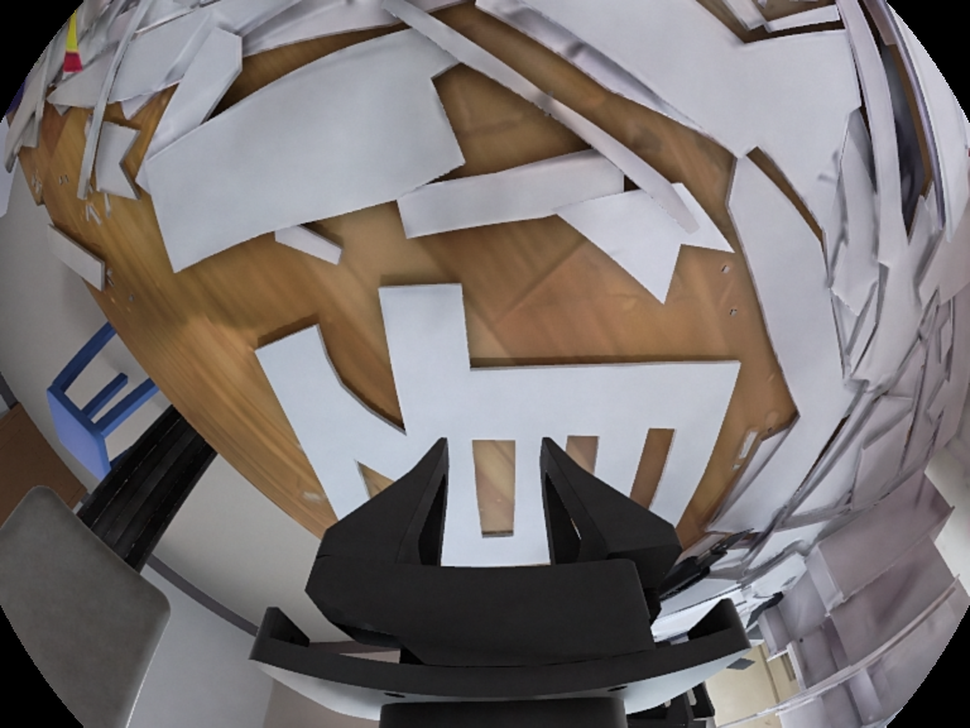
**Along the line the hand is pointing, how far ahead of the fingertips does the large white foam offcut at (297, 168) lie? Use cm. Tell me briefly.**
3.2 centimetres from the fingertips.

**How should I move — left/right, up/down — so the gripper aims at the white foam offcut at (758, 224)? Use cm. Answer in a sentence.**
The move is 12.2 centimetres to the right and 9.5 centimetres up.

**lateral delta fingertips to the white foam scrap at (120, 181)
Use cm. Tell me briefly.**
Close to 20.5 centimetres to the left.

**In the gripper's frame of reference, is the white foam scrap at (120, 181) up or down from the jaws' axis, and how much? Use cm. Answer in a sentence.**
The gripper's vertical error to the white foam scrap at (120, 181), expressed in its own frame, is 13.4 centimetres up.

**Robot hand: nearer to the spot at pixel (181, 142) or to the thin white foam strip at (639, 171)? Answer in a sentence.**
My pick is the thin white foam strip at (639, 171).

